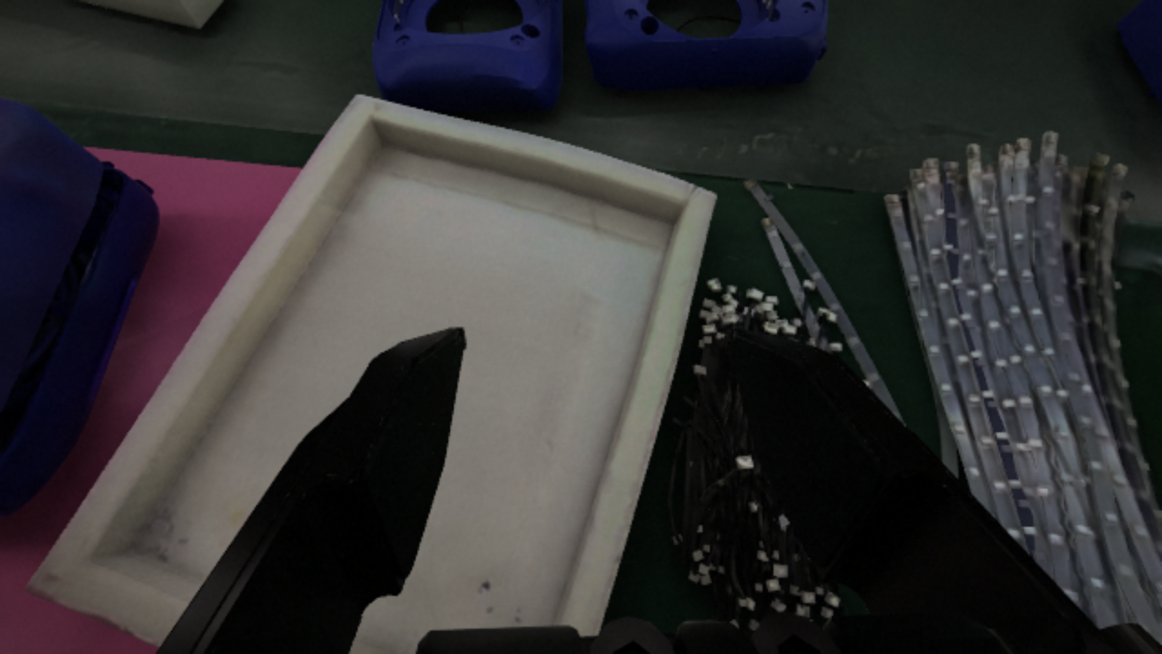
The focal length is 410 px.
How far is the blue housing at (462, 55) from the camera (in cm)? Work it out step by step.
Physical size: about 16.5 cm
Opposite edges: (372, 55), (562, 55)
Apparent size = 562 - 372 = 190 px
Depth = focal length * physical size / apparent size = 410 * 16.5 / 190 = 35.6 cm
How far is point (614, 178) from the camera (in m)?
0.302
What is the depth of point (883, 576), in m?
0.063
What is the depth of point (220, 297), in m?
0.262
